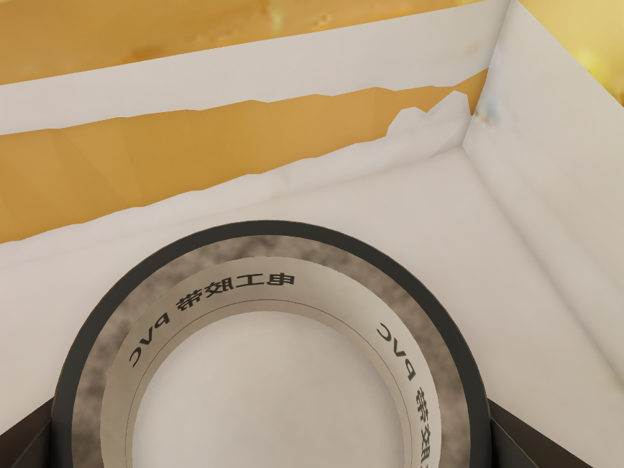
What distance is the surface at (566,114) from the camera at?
Around 5.0 inches.
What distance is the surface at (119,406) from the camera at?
Around 3.3 inches.
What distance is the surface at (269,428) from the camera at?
Around 4.3 inches.
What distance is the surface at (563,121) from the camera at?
Around 5.1 inches.
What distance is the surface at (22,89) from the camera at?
Around 4.6 inches.
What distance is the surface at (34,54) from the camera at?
Around 4.4 inches.
